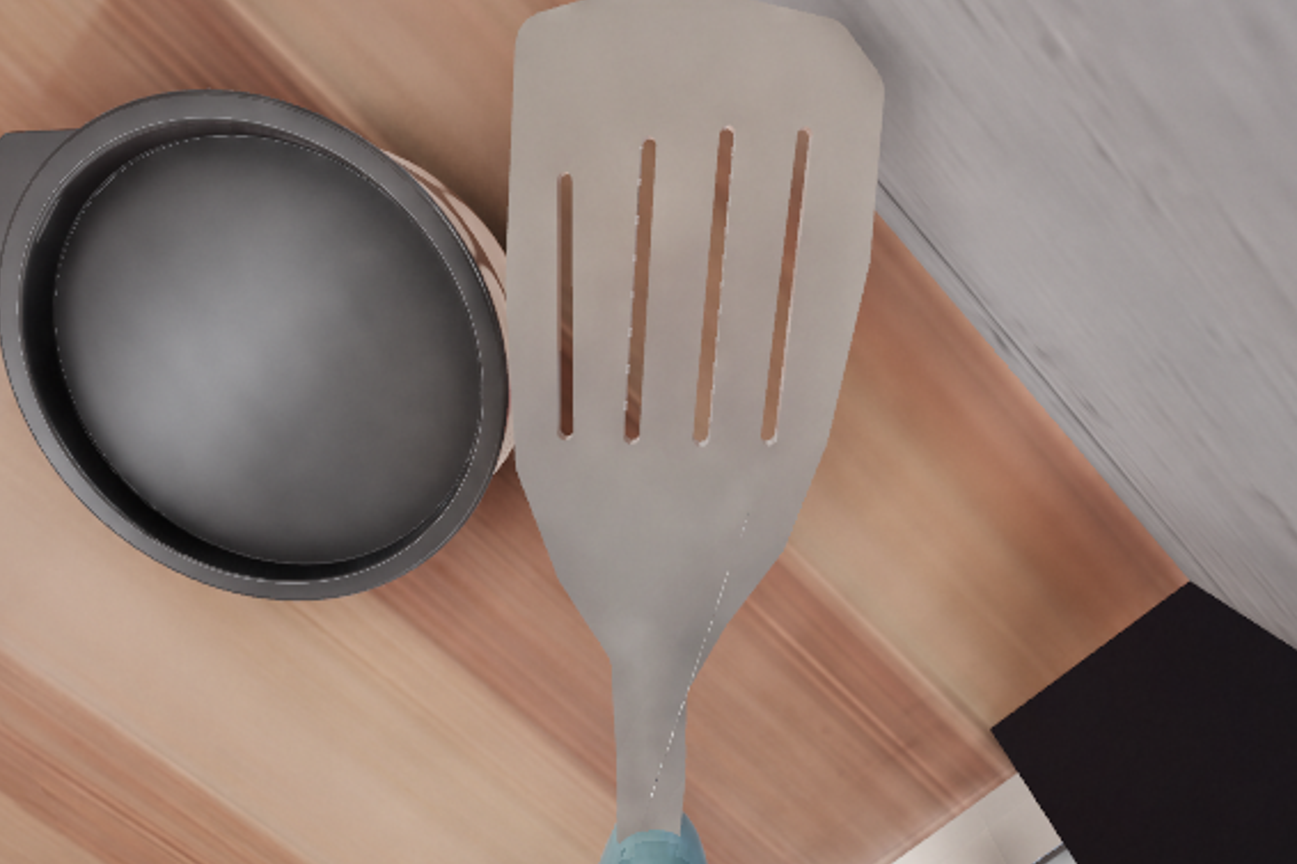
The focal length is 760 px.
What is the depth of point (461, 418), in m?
0.11
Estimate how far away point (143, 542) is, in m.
0.11
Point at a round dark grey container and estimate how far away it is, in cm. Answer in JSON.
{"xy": [168, 379], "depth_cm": 10.5}
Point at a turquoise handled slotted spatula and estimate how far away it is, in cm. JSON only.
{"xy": [688, 537], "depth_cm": 8.1}
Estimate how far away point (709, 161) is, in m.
0.07
